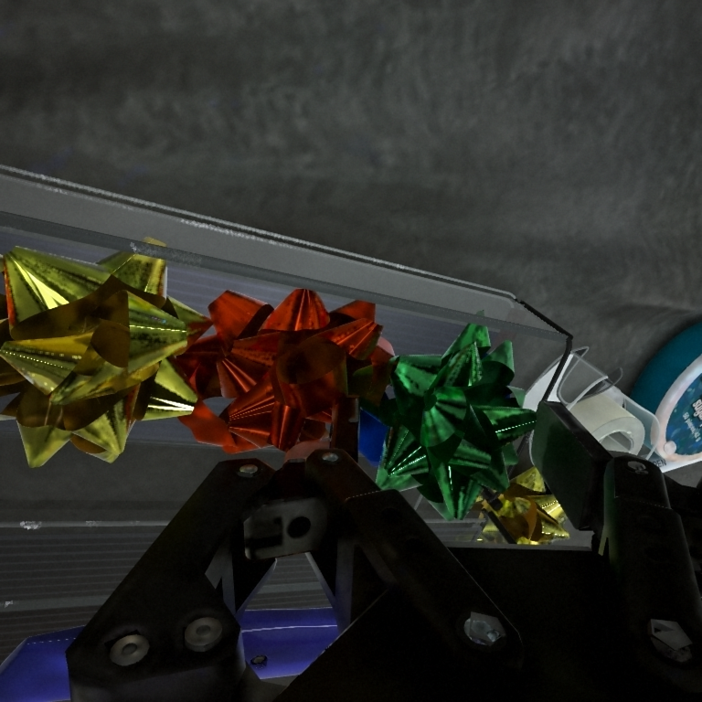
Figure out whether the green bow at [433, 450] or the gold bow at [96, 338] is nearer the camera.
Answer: the gold bow
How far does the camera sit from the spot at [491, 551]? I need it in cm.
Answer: 9.7 centimeters
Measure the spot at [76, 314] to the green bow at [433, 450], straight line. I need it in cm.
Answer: 11.7 centimeters
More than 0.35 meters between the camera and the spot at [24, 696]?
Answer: no
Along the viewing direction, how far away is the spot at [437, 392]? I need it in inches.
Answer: 6.0 inches
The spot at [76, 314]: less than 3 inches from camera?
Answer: no
